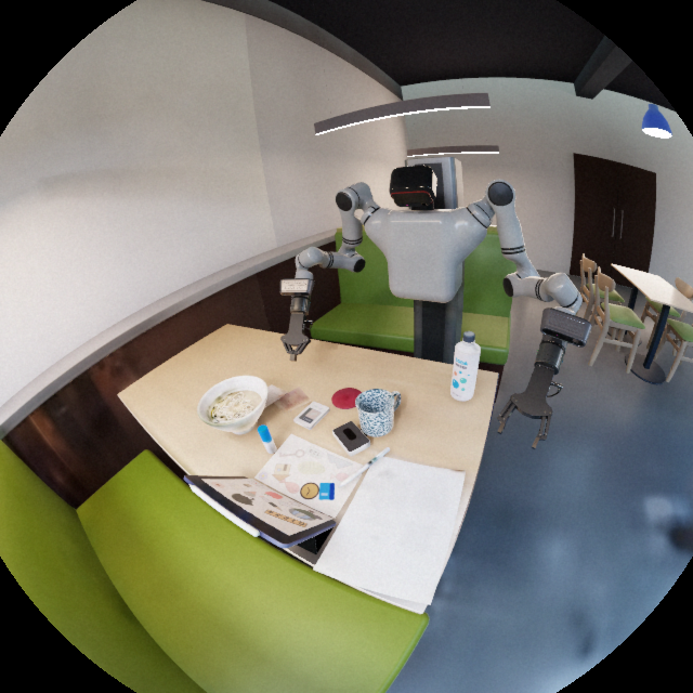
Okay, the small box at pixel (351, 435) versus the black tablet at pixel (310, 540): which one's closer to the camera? black tablet
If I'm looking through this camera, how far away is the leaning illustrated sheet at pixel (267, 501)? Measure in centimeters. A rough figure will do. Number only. 46
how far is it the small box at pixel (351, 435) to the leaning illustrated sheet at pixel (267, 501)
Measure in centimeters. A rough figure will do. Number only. 26
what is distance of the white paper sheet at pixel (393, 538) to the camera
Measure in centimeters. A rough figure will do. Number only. 42
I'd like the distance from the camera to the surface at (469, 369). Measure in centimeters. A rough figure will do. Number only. 65
